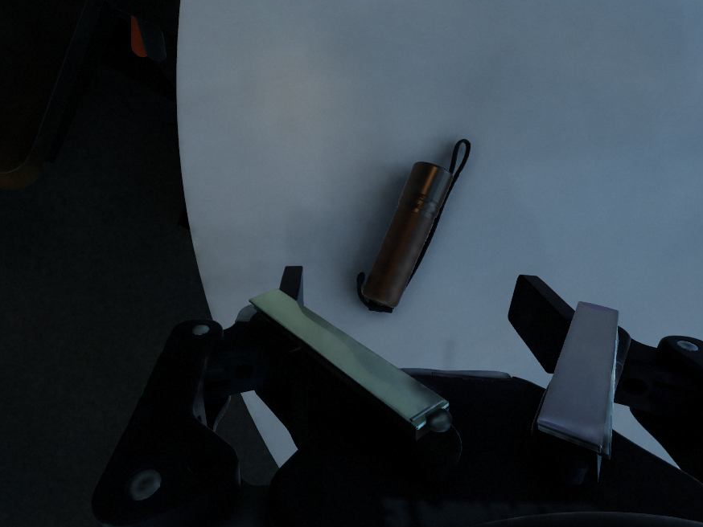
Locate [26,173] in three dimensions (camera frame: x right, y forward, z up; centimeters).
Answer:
(-20.8, 24.3, 5.7)

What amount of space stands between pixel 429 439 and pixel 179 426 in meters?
0.049

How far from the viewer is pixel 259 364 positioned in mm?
112

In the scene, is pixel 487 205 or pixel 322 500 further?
pixel 487 205

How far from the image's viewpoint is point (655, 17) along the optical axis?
28.3 centimetres

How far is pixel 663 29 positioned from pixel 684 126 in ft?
0.220

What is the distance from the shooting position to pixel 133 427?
0.243 feet

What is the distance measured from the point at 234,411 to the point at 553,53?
38.83 inches

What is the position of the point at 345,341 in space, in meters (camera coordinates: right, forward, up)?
(-0.002, 0.092, -0.019)

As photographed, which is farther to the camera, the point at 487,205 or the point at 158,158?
the point at 158,158

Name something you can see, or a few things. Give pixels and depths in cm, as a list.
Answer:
- flashlight (419, 199): 24.3 cm

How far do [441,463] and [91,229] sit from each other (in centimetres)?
108.4

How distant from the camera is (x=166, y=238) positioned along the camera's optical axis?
95.2cm

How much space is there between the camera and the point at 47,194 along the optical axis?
91.5 cm

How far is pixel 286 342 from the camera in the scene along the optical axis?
0.102 m

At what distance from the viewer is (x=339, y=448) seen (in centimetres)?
7.8

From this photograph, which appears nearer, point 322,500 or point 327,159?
point 322,500

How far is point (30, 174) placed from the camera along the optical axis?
246 mm
